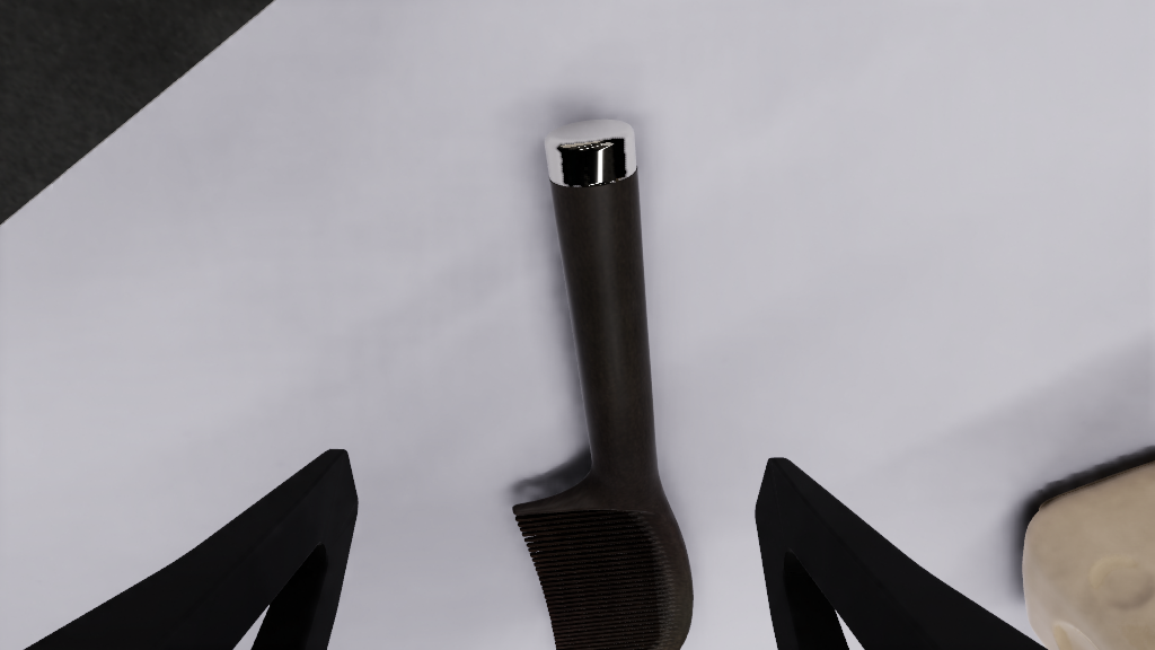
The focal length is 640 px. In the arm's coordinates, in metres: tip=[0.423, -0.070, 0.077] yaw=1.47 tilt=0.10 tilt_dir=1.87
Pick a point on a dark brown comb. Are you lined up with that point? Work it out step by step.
Dark brown comb: pixel (616, 523)
Going straight down, the gripper lands at: (539, 298)
Gap right in the picture ≈ 0.024 m
Gap up in the picture ≈ -0.076 m
Picture right, in the arm's axes = (cos(yaw), sin(yaw)) = (cos(1.47), sin(1.47)) = (0.101, 0.995)
Picture up, in the arm's axes = (-sin(yaw), cos(yaw)) = (-0.995, 0.101)
Move = gap right × picture right + gap up × picture up = 0.024 × (0.101, 0.995) + (-0.076) × (-0.995, 0.101) = (0.078, 0.016) m
New position = tip + move = (0.423, -0.070) + (0.078, 0.016) = (0.501, -0.054) m
Length of the move = √(0.078² + 0.016²) = 0.080 m
Lined up (within 0.02 m)? 0.080 ≥ 0.02, so no
